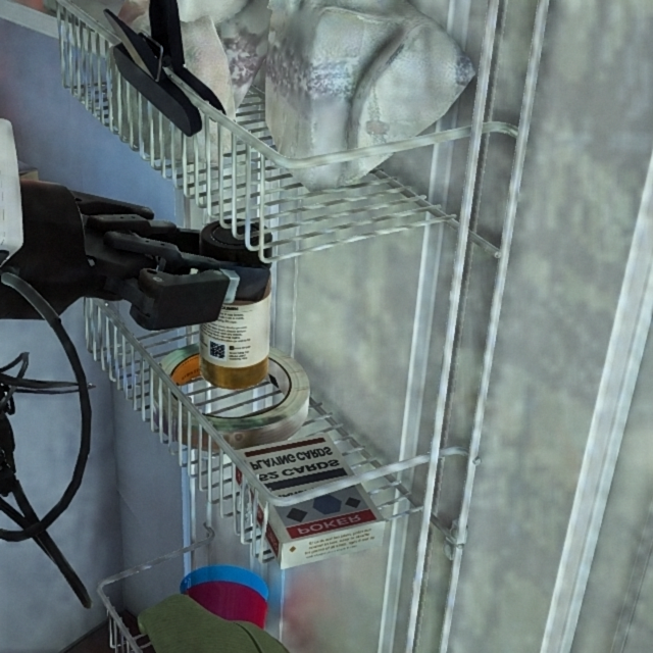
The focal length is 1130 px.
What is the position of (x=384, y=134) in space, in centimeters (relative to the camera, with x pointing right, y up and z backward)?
(3.0, 9.9, -58.1)

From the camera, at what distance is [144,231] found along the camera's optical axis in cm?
66.4

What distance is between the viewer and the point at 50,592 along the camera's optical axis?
1.838 metres

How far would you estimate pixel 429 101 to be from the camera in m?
0.567

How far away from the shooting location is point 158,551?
1847 millimetres

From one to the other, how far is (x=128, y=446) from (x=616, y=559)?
1304mm

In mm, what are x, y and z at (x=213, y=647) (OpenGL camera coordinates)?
(-79, -225, -788)

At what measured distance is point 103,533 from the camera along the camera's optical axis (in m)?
1.885

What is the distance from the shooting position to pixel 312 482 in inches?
26.24

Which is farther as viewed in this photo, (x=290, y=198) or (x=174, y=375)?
(x=174, y=375)

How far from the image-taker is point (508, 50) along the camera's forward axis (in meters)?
0.523

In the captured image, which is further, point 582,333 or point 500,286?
point 500,286

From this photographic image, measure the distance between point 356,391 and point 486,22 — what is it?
0.308 meters

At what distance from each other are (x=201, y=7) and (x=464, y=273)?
20.5 centimetres

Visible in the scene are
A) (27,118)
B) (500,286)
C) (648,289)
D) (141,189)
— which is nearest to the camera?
(648,289)

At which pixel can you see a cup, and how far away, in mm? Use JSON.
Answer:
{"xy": [252, 583], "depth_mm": 946}

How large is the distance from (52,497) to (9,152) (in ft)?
4.304

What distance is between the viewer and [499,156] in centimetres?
54.9
